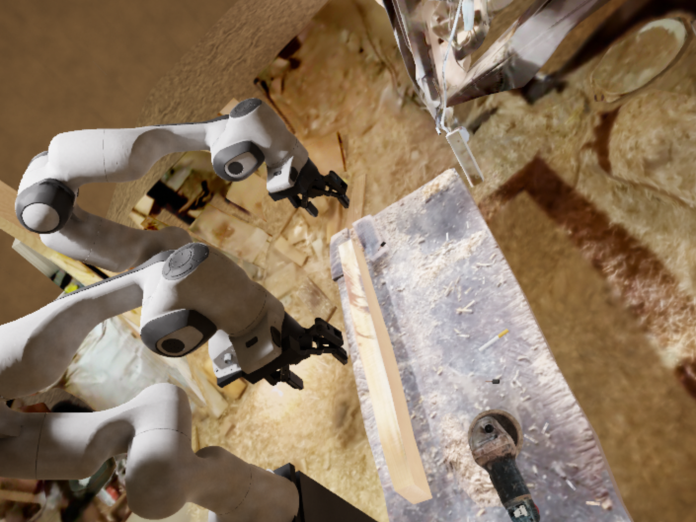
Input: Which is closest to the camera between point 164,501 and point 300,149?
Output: Point 164,501
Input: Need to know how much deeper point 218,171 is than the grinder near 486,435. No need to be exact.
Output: 9 inches
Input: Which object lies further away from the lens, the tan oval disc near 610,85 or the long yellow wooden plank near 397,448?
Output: The tan oval disc
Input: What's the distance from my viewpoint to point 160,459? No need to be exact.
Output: 41 inches
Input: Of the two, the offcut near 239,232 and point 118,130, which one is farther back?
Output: The offcut near 239,232
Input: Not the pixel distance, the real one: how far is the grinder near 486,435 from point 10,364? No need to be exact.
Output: 30 inches
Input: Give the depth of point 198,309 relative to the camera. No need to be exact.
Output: 34 inches
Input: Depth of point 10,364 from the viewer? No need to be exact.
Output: 34 inches
